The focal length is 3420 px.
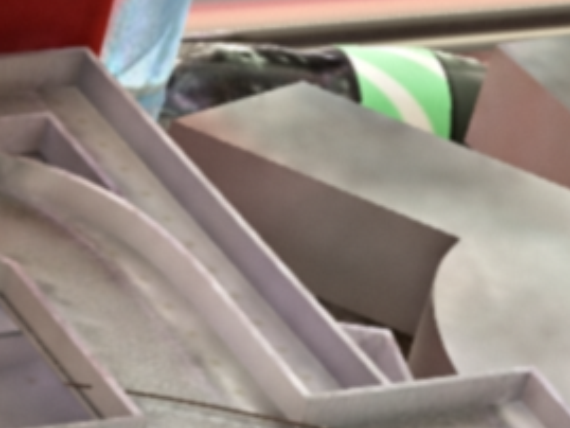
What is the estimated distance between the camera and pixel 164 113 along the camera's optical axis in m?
1.496

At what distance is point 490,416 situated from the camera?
1.162 m

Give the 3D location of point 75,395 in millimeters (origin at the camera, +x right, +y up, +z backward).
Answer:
(-68, -59, -1114)

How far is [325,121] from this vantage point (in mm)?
1370

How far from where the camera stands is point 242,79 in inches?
58.47

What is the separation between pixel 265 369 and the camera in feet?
3.736

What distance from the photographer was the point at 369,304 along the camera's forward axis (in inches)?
53.07

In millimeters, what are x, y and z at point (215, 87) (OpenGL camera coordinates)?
(-30, 54, -1478)

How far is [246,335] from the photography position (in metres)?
1.147

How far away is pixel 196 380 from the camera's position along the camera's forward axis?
113.5 cm

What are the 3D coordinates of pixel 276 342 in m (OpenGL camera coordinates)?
(-0.003, -0.045, -1.201)

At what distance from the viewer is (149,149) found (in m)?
1.276
